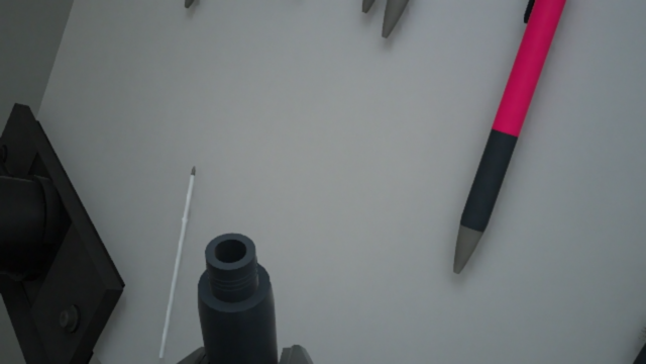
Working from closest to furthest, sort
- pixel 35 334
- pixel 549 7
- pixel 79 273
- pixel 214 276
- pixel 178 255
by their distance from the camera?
1. pixel 214 276
2. pixel 549 7
3. pixel 178 255
4. pixel 79 273
5. pixel 35 334

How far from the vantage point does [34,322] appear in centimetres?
49.1

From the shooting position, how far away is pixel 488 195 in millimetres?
272

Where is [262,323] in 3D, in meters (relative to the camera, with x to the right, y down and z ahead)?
(-0.008, 0.018, 0.097)

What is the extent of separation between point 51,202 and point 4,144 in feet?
0.363

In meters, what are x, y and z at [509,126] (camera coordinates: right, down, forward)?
(0.065, -0.019, 0.269)

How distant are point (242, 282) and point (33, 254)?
16.89 inches

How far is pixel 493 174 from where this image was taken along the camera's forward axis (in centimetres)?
27.1

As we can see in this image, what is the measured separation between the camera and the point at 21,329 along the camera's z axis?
1.690 ft

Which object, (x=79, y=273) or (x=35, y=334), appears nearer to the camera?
(x=79, y=273)

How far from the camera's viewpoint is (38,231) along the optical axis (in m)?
0.482

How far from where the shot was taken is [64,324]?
0.448 meters

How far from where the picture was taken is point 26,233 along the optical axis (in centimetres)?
47.7

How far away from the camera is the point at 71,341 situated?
453 mm

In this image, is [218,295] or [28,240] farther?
[28,240]

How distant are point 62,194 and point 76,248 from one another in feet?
0.150

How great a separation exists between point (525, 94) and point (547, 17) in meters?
0.027

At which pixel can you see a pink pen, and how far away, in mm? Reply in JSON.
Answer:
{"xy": [497, 151], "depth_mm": 270}
